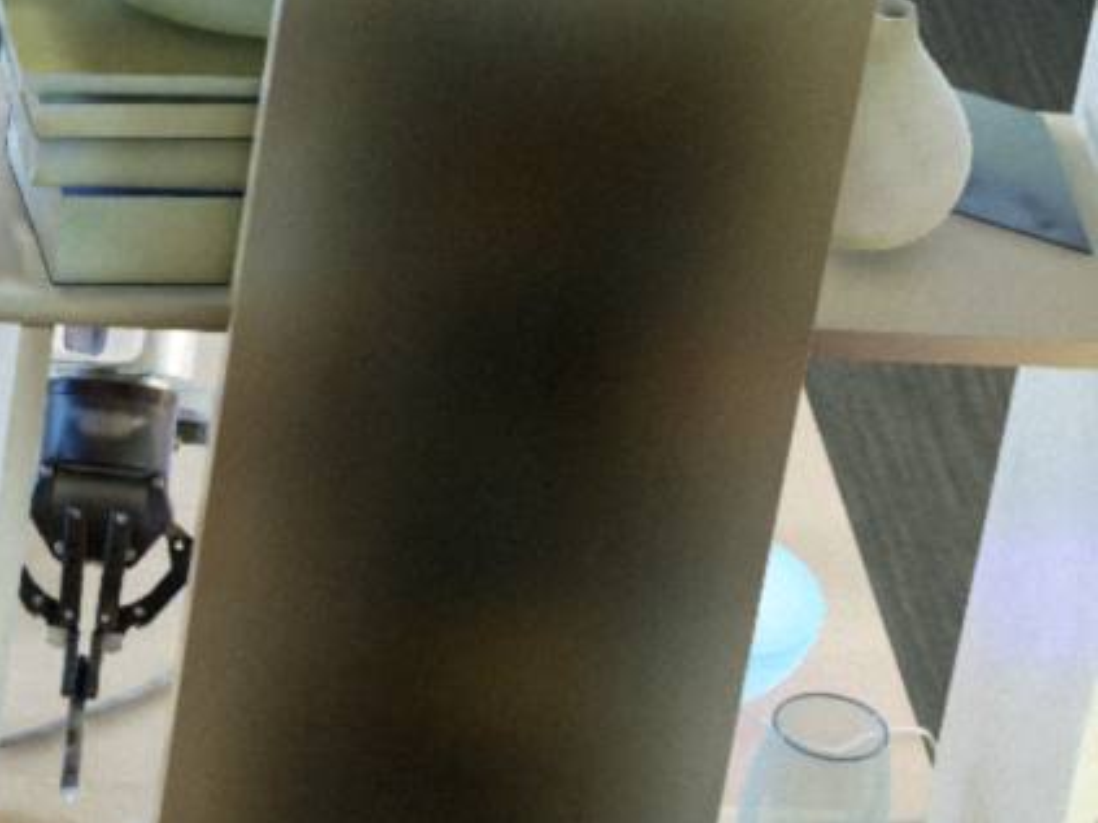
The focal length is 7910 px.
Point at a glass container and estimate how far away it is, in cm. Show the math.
Position in the image: (793, 803)
Opposite edges: (739, 800), (889, 800)
Size in pixels = 889 - 739 = 150 px
Real size ≈ 8.3 cm
Distance from the camera = focal length * real size / size in pixels = 7910 * 8.3 / 150 = 437.7 cm
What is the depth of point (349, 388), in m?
4.027
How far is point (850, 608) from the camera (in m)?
4.729
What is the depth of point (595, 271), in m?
4.003
